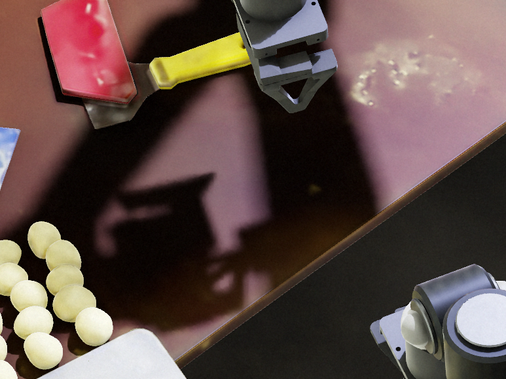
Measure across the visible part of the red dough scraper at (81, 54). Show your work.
Physical size ~ 6.7 cm
Opposite edges: (53, 63), (120, 44)
Size in pixels = sqrt((120 - 53)**2 + (63 - 44)**2) = 70 px
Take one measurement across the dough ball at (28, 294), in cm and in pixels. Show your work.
Physical size ~ 3.2 cm
Opposite edges: (10, 298), (46, 292)
Size in pixels = sqrt((46 - 10)**2 + (298 - 292)**2) = 36 px
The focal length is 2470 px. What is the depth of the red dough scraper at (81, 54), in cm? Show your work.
Depth = focal length * physical size / size in pixels = 2470 * 6.7 / 70 = 236.4 cm
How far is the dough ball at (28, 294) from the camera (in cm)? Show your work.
Depth = focal length * physical size / size in pixels = 2470 * 3.2 / 36 = 219.6 cm
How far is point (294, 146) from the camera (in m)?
2.257
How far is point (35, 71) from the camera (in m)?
2.320
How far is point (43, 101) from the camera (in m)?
2.298
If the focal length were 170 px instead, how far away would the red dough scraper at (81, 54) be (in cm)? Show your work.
Depth = focal length * physical size / size in pixels = 170 * 6.7 / 70 = 16.3 cm
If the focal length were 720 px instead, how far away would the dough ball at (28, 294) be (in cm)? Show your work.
Depth = focal length * physical size / size in pixels = 720 * 3.2 / 36 = 64.0 cm
